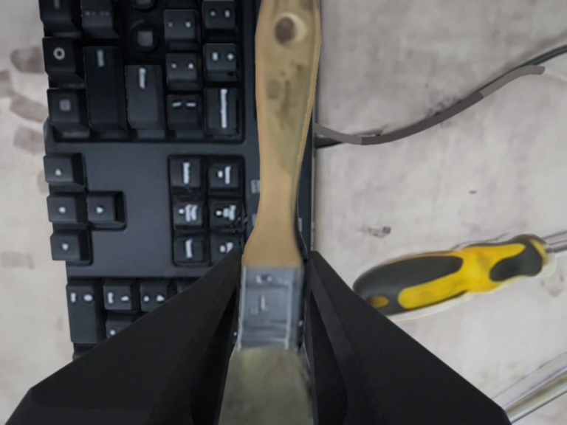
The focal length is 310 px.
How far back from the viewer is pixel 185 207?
0.157m

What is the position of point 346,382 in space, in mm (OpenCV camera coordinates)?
(12, 33, 61)

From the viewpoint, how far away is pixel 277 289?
11.6cm

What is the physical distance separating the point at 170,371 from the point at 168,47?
0.503 feet

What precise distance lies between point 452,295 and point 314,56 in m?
0.131

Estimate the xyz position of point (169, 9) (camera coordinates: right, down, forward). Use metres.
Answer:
(-0.053, -0.095, 0.146)

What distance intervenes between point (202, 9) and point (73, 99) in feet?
0.250

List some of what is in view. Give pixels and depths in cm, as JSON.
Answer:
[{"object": "yellow black screwdriver", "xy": [428, 278], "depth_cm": 15.7}]

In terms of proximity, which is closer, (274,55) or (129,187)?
(274,55)

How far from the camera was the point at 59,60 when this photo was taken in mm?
148

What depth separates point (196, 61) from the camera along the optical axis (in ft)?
0.486

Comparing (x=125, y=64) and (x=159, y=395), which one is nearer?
(x=159, y=395)

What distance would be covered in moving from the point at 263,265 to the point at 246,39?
11.3 centimetres

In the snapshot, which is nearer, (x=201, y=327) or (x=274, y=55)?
(x=201, y=327)

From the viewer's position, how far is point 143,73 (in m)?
0.149

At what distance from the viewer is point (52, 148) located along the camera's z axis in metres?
0.161

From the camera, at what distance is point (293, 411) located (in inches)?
4.73

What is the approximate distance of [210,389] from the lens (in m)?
0.089
